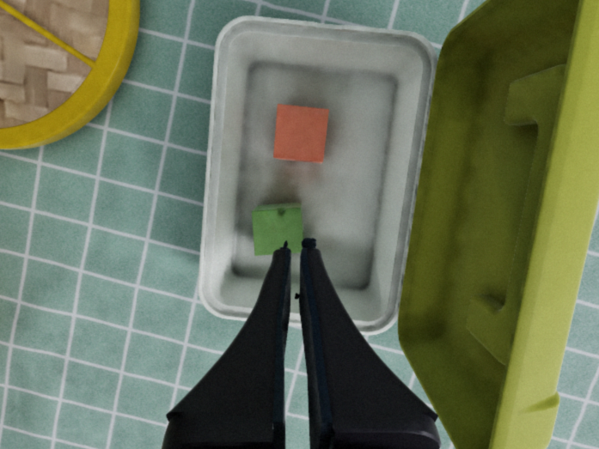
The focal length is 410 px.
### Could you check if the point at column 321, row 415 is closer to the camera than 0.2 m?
yep

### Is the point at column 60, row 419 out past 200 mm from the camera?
yep

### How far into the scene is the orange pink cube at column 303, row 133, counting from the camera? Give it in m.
0.270

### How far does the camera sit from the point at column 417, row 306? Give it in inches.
10.1

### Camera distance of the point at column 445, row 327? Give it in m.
0.245

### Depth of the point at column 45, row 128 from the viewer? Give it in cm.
29.2

